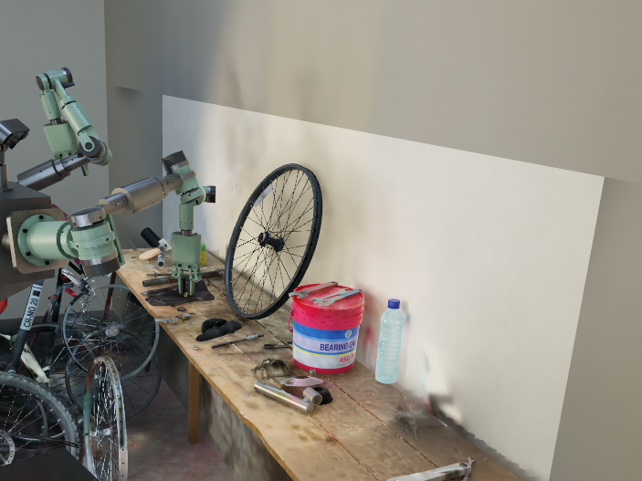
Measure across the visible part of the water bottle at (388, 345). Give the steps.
Physical size ≈ 22.5 cm
Edge pixels: (385, 383), (394, 298)
Apparent size = √((394 − 385)² + (383 − 298)²) = 85 px
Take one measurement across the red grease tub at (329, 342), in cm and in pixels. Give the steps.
Physical size ≈ 17.2 cm
Edge pixels: (293, 334), (357, 339)
Apparent size = √((357 − 293)² + (339 − 334)²) = 64 px
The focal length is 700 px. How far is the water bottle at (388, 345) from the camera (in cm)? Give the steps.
Distance from the camera = focal length × physical size / apparent size = 700 × 22.5 / 85 = 185.3 cm
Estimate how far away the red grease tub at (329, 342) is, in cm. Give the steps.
Distance from the camera = focal length × physical size / apparent size = 700 × 17.2 / 64 = 188.1 cm
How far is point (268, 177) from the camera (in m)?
2.344
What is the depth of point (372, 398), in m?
1.744
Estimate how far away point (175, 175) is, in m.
1.909
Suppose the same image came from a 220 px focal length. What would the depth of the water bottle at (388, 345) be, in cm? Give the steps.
Distance from the camera = focal length × physical size / apparent size = 220 × 22.5 / 85 = 58.2 cm
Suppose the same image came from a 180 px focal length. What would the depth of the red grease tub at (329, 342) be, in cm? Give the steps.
Distance from the camera = focal length × physical size / apparent size = 180 × 17.2 / 64 = 48.4 cm
